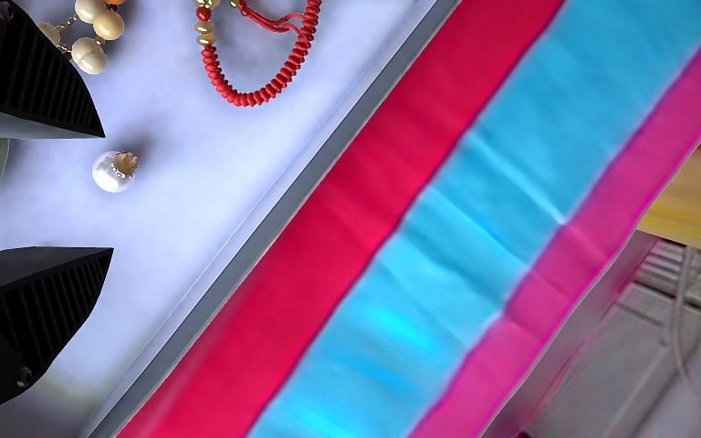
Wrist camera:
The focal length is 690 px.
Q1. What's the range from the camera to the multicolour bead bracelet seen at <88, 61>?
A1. About 8.8 in from the camera.

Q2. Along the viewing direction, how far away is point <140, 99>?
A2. 9.5 in from the camera.

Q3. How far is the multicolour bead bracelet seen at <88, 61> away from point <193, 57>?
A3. Close to 1.5 in.

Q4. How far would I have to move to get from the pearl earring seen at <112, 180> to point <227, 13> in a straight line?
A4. Around 2.8 in.

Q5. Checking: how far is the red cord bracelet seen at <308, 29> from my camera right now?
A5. I'd say 9.0 in.

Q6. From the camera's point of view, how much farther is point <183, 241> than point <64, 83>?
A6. By about 3.9 in.

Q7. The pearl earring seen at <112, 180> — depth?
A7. It's 9.1 in away.

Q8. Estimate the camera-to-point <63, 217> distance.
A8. The camera is 9.5 in from point <63, 217>.

